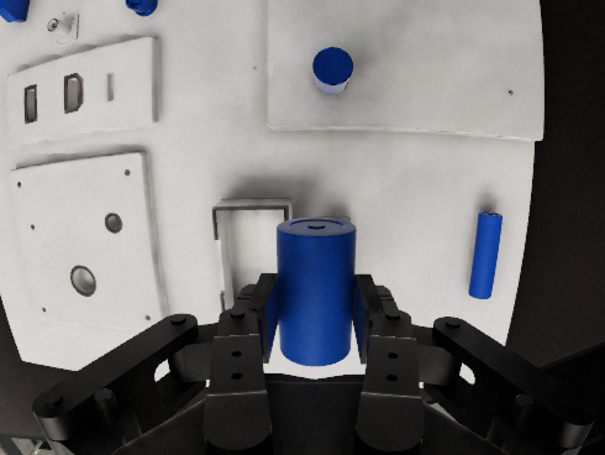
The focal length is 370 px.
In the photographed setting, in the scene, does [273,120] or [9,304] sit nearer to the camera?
[273,120]

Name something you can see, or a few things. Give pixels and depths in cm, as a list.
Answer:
- blue short cylinder [336,63]: 13.8 cm
- small blue stepped cylinder [147,1]: 16.6 cm
- thin blue cylinder [492,231]: 18.6 cm
- large blue cylinder [311,268]: 14.0 cm

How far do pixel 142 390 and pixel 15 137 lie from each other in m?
0.21

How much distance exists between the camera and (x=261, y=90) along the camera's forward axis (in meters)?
0.19

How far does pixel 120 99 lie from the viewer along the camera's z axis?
18.4 cm

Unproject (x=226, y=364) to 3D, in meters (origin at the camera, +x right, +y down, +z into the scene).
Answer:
(-0.017, 0.031, 0.079)

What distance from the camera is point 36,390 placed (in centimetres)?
26.0

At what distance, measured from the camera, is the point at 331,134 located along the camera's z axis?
193 mm

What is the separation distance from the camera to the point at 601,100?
0.18 metres

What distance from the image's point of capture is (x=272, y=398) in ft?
0.25

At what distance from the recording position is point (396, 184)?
0.647ft

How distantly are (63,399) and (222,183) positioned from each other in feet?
0.49

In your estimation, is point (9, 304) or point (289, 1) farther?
point (9, 304)

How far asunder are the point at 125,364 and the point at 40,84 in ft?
0.65

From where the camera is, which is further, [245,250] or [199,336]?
[245,250]

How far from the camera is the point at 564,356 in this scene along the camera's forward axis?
226 mm

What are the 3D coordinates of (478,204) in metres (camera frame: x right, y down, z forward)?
(0.101, -0.014, 0.197)

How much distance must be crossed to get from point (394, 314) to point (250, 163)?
0.12 meters
